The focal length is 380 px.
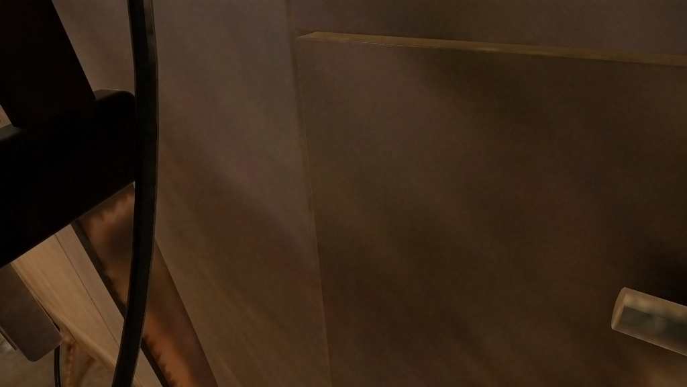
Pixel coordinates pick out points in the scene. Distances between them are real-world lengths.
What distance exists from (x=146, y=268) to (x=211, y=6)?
0.095 meters

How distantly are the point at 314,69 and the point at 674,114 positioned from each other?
9.5 cm

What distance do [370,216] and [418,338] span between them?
0.200 ft

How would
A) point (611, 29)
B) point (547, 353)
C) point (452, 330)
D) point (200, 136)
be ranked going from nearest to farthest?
point (611, 29) → point (547, 353) → point (452, 330) → point (200, 136)

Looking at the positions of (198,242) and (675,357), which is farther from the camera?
(198,242)

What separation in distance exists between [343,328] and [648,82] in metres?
0.158

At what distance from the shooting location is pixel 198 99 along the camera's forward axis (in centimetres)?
16.7

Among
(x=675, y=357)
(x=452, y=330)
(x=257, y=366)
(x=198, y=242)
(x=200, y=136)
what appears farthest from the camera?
(x=257, y=366)

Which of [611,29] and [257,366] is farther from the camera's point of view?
[257,366]

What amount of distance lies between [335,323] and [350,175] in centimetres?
9.1

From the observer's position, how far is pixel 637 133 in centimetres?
8.5

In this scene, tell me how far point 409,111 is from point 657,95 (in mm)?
58

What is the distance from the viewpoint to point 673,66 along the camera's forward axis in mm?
77

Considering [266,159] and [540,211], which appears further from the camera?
[266,159]

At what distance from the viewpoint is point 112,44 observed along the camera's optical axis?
184 mm

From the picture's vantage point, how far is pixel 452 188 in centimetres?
11.8

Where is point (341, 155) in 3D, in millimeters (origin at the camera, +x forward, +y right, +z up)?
(137, -1, 14)

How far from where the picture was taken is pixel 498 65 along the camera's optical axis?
0.094 metres

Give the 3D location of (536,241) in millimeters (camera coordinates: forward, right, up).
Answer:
(111, 57, -14)

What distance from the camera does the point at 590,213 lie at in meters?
0.099

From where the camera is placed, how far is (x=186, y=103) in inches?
6.82

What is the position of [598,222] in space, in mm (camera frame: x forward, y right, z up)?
(99, 67, -8)

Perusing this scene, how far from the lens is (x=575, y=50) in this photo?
0.092 meters
